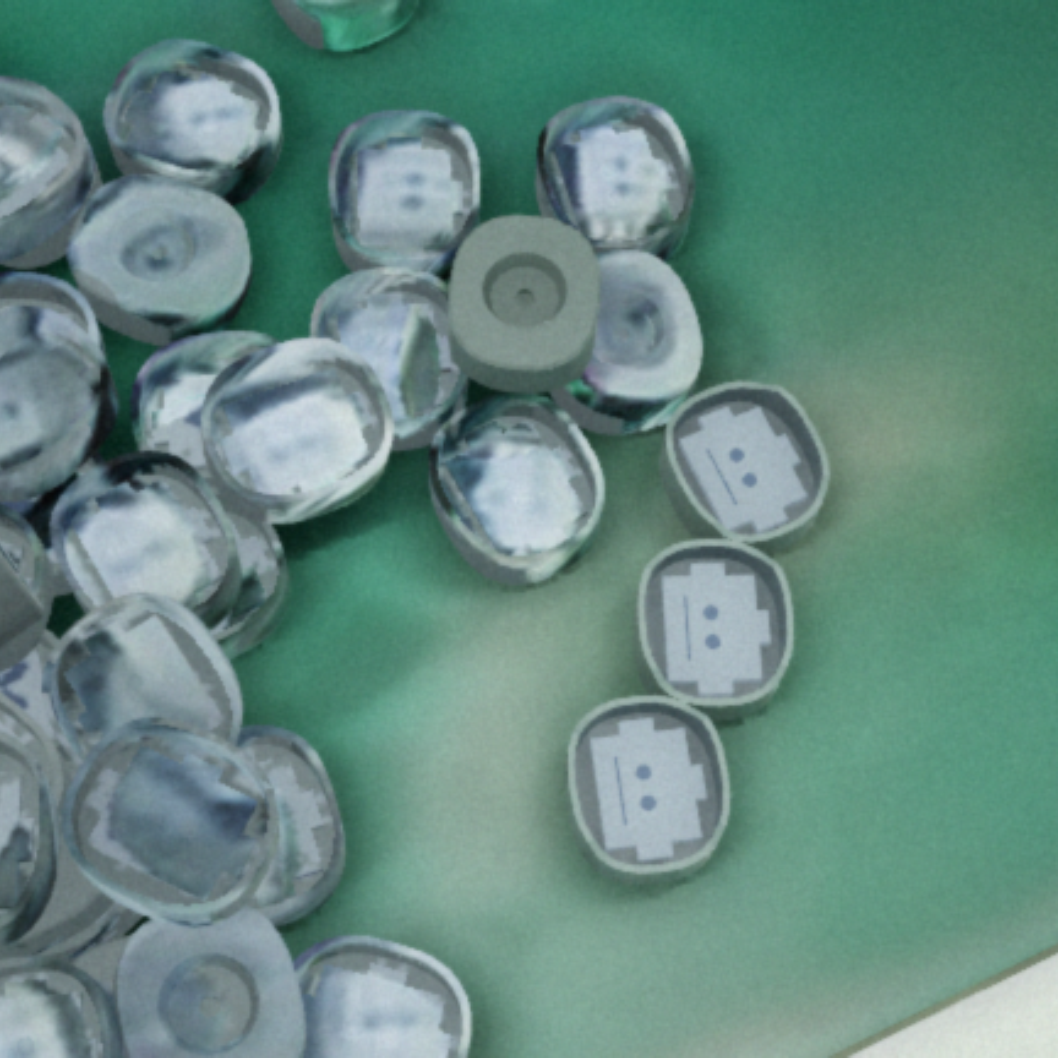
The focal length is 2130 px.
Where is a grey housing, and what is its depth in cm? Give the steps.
Location: (513, 324)
Edge pixels: (525, 215), (525, 394)
Size in pixels = 394 - 215 = 179 px
Actual size ≈ 3.0 cm
Depth = focal length · actual size / size in pixels = 2130 · 3.0 / 179 = 35.7 cm
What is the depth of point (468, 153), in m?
0.377
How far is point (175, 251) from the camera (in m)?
0.370
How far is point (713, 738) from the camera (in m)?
0.338
